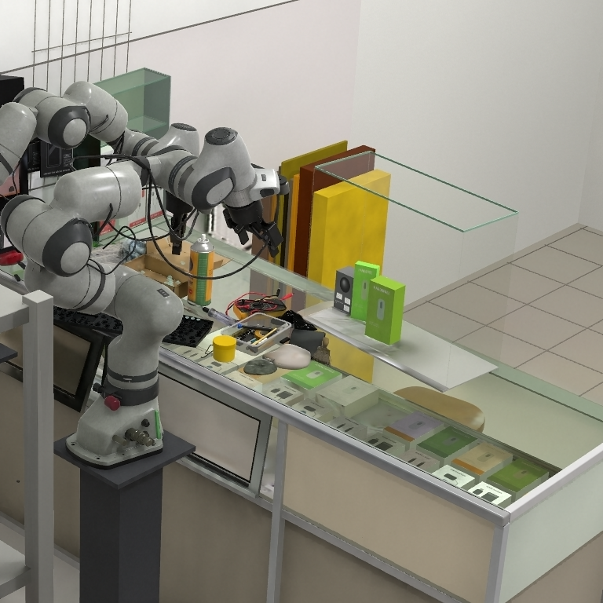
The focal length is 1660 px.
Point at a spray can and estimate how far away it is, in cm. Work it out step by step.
Pixel: (204, 255)
Edge pixels: (190, 254), (214, 256)
Size in the image = √((214 - 190)² + (256 - 254)²) = 24 px
Real size ≈ 6.3 cm
Distance from the camera = focal length × real size / size in the image = 1660 × 6.3 / 24 = 435.8 cm
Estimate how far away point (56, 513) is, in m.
4.67
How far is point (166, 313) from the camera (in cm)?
346.9
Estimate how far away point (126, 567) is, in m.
3.73
